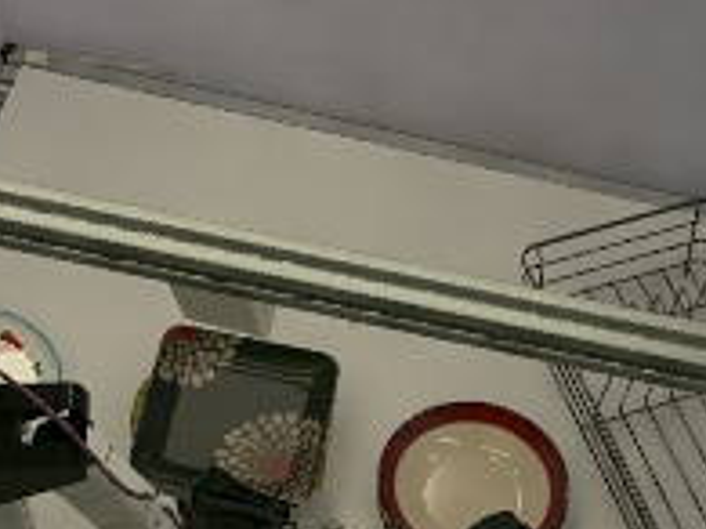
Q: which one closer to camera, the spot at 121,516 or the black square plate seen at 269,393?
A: The spot at 121,516
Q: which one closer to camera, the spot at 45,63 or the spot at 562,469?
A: The spot at 562,469
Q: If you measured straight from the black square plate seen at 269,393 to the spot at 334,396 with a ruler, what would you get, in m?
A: 0.07 m
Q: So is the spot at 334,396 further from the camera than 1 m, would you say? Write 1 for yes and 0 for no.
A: 1
